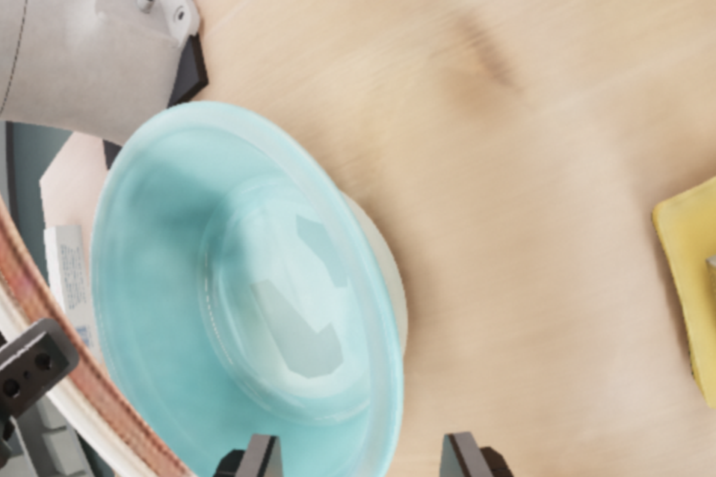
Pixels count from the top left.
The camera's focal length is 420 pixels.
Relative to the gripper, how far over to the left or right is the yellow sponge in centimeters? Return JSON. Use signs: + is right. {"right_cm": 13.9}
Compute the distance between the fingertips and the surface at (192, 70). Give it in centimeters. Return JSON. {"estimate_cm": 30.0}
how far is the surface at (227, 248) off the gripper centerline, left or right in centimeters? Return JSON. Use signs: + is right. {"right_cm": -9.4}
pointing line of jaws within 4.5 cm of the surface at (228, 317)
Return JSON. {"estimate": false}
